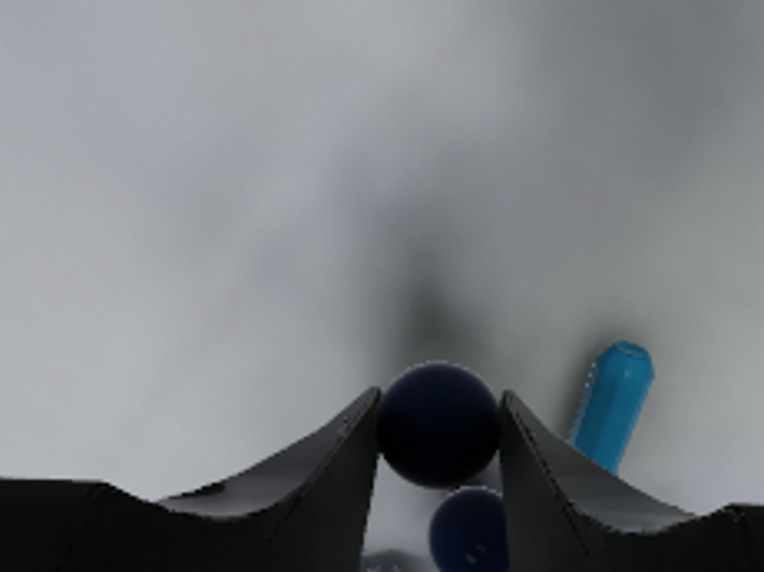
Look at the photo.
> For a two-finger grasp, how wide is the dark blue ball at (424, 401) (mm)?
31
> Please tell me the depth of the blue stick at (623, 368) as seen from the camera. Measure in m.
0.158
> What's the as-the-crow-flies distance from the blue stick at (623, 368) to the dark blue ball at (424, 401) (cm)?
6.5
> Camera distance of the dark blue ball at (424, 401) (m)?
0.127
